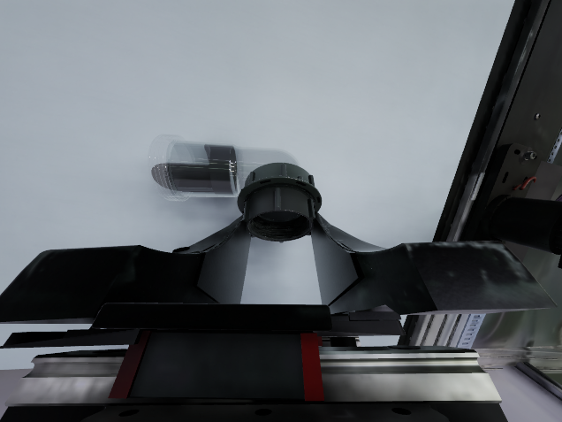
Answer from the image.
the point at (327, 72) z distance from camera = 183mm
the point at (442, 50) z distance from camera = 198mm
the point at (167, 23) z distance from camera = 153mm
the point at (22, 148) z distance from camera = 155mm
the point at (95, 357) z distance from camera = 31mm
the point at (401, 112) z distance from camera = 206mm
camera depth of the point at (514, 345) = 348mm
Euclidean the point at (327, 72)–the point at (22, 148) = 300mm
